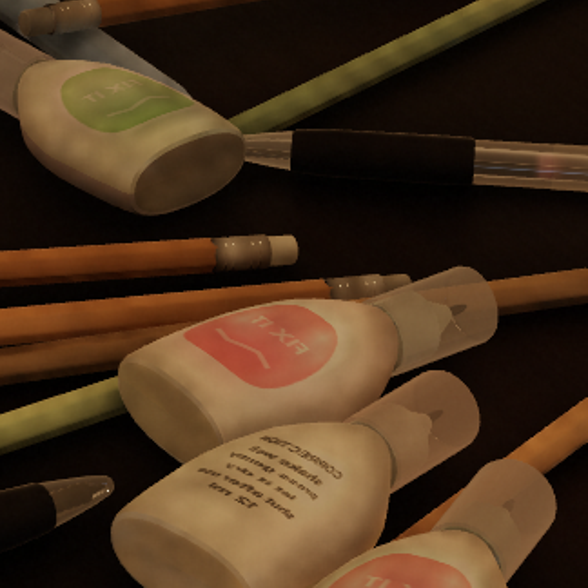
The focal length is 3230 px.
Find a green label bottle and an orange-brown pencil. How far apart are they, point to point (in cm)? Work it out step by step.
Green label bottle: pixel (173, 164), depth ≈ 70.5 cm
Orange-brown pencil: pixel (44, 363), depth ≈ 64.6 cm
Difference across the image ≈ 4.9 cm
Depth difference = 70.5 - 64.6 = 5.9 cm
Total distance = √(difference across the image² + depth difference²) = √(4.9² + 5.9²) = 7.7 cm
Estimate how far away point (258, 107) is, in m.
0.74
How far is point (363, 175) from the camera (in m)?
0.72
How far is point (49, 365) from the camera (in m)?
0.65
